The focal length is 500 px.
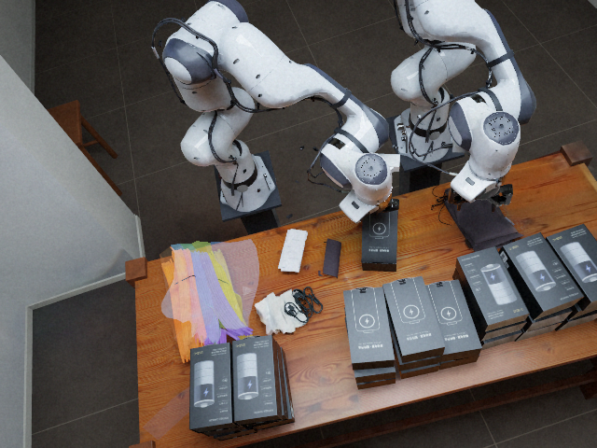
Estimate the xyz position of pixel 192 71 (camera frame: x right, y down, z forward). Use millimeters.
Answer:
(-215, -310, 1007)

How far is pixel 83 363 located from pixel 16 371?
0.887 ft

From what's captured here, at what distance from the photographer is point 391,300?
119.7cm

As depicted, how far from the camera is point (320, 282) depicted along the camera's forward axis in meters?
1.451

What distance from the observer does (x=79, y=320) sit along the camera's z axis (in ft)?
7.664

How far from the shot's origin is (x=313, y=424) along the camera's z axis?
1255 millimetres

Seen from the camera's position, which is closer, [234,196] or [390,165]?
[390,165]

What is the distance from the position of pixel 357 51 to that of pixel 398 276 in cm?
194.7

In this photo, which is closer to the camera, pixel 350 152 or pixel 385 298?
pixel 350 152

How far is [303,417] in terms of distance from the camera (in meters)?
1.267

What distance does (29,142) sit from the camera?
1670 millimetres

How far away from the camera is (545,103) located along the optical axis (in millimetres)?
2551

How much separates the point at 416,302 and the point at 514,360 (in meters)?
0.317

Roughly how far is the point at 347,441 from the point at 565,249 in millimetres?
979

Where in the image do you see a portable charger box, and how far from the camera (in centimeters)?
[208,372], 117.6 centimeters

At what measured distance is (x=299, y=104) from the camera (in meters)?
2.824

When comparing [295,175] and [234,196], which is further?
[295,175]

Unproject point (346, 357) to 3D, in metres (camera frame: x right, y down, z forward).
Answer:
(0.129, 0.356, 1.328)
